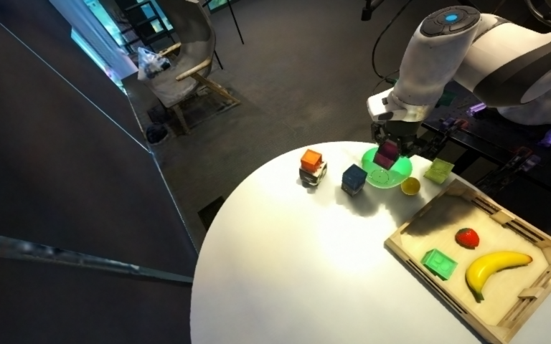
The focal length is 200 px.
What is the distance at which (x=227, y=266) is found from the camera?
0.65 m

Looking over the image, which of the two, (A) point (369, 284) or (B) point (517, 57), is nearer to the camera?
(B) point (517, 57)

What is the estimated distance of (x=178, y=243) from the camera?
4.120 feet

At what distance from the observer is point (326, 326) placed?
1.716 ft

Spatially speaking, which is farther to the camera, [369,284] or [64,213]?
[64,213]

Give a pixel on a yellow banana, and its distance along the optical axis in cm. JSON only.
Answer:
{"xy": [490, 260], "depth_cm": 50.2}

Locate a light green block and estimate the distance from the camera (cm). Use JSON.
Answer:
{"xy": [440, 168], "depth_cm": 64.5}

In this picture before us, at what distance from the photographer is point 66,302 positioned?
0.52m

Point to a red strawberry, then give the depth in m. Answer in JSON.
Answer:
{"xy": [473, 239], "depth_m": 0.533}

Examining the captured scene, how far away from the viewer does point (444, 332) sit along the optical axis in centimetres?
47.6

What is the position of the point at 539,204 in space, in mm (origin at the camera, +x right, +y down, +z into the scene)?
(1639, 202, 1224)

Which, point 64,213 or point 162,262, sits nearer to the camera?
point 64,213

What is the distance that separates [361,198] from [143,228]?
1048 millimetres

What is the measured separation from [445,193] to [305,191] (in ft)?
1.48

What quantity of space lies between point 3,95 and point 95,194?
48.8cm

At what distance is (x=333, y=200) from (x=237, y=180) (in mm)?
1171

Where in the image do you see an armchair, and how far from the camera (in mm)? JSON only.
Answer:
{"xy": [189, 74], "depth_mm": 1812}

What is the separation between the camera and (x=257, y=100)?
231.7 centimetres

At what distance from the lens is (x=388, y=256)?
58.2cm

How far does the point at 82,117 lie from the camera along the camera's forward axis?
4.097 feet

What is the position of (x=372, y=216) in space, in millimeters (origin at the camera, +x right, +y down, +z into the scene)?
(321, 148, 652)
